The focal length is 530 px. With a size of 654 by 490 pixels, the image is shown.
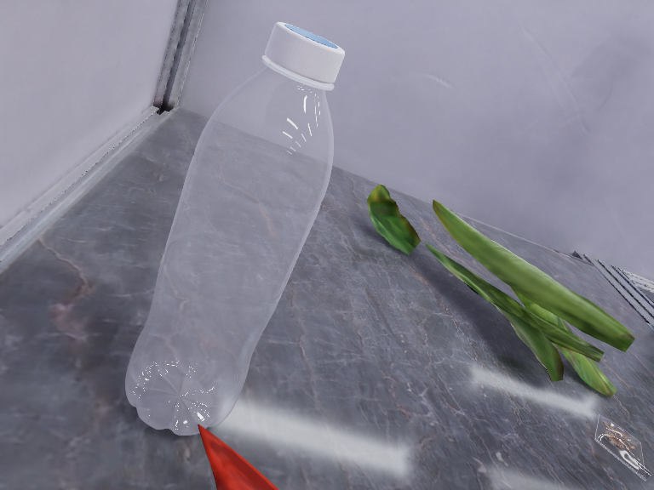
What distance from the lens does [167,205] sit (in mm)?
489

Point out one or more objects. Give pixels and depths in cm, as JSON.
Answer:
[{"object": "small clear zip bag", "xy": [607, 437], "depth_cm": 41.7}, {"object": "clear water bottle", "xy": [253, 200], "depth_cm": 21.3}]

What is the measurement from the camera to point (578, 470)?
0.39 meters

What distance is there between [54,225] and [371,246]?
1.050 ft

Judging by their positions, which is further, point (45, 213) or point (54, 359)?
point (45, 213)

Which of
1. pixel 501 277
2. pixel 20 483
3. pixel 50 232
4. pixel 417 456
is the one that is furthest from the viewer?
pixel 501 277

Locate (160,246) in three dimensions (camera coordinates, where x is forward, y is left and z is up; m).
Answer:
(0.427, 0.134, -0.001)

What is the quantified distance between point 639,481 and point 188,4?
73.0cm

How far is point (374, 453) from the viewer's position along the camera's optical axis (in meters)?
0.32

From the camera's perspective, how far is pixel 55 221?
40.0cm

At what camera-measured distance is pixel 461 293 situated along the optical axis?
22.79 inches

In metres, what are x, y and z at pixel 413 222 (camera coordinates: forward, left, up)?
(0.714, -0.116, 0.030)

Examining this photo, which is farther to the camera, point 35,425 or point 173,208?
point 173,208

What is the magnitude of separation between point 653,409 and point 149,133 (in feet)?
2.00

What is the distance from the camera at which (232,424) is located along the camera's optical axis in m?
0.30

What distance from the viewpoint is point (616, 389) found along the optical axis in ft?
1.73

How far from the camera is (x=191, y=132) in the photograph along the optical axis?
67.6 cm

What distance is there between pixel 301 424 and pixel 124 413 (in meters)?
0.10
